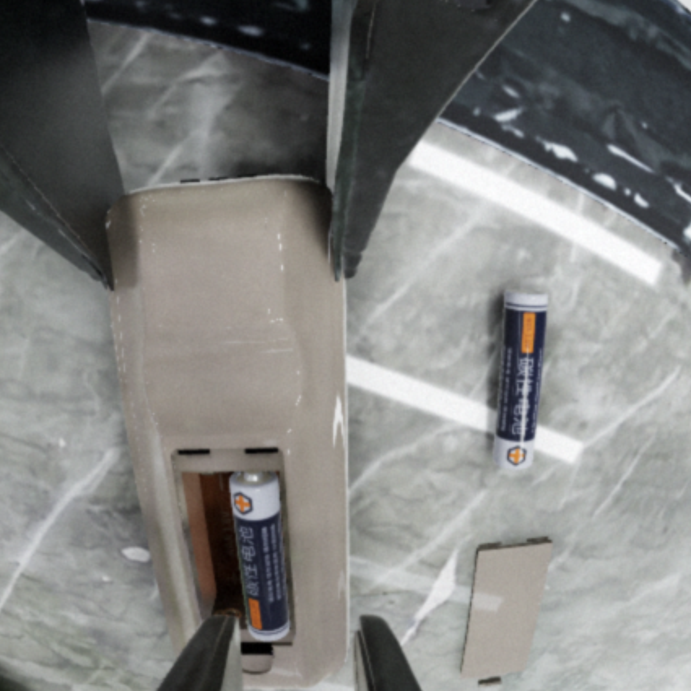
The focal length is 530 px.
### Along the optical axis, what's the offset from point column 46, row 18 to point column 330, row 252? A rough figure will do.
3 centimeters.

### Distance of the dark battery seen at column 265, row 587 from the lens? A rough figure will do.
11 centimeters.

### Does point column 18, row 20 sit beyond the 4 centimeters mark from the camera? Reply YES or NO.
YES.

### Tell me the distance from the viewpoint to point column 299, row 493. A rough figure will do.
11 centimeters.

